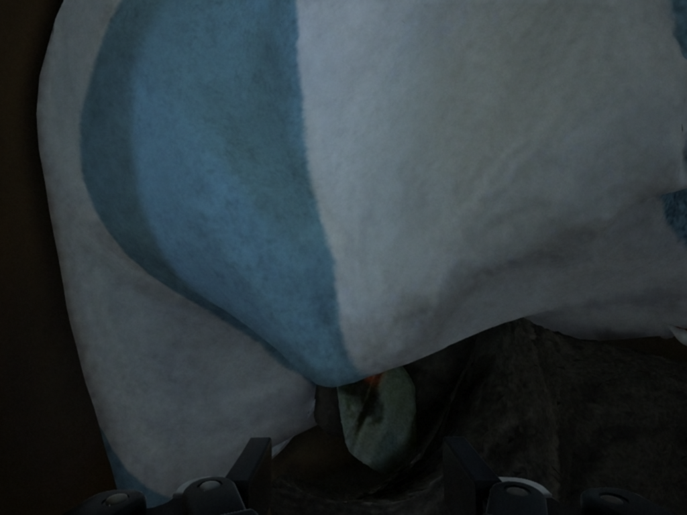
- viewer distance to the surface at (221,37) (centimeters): 15
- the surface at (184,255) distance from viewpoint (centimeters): 14
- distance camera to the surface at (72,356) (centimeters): 19
